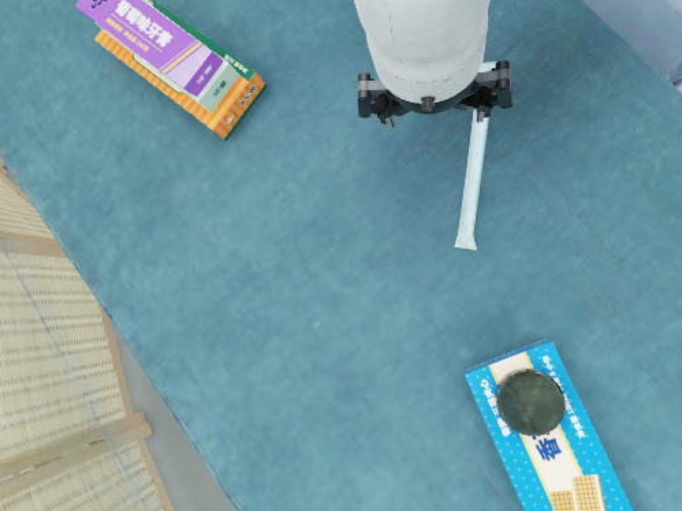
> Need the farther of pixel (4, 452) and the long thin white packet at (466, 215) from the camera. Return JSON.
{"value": "pixel (4, 452)"}
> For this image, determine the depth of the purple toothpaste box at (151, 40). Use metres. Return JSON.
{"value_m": 0.651}
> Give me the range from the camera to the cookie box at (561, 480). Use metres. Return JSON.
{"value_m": 0.620}
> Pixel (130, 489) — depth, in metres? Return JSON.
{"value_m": 1.381}
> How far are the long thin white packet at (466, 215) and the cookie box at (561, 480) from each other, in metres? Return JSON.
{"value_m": 0.289}
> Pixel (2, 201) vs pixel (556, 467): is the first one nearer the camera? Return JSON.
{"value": false}
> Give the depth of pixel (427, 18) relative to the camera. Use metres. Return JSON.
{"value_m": 0.348}
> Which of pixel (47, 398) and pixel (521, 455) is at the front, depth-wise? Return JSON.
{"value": "pixel (521, 455)"}
